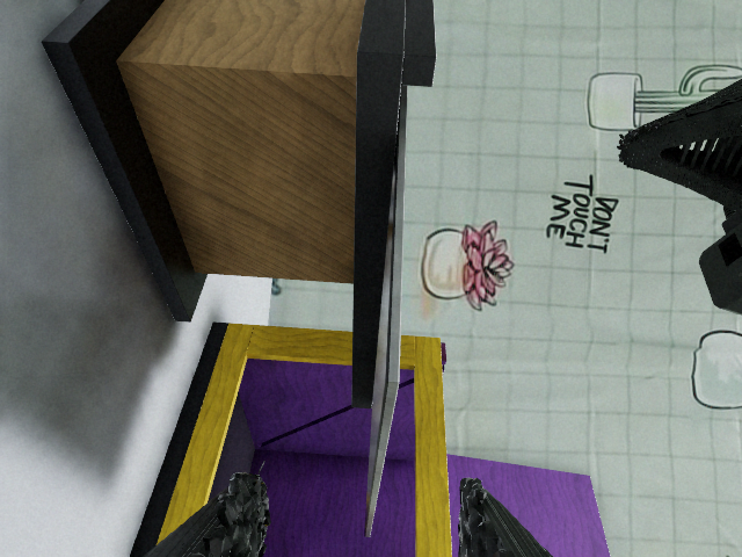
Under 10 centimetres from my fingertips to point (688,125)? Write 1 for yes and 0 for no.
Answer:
0
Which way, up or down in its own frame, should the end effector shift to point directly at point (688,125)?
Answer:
up
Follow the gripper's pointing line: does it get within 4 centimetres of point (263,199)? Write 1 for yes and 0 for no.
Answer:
0
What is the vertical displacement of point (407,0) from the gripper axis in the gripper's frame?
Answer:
up 9.5 centimetres
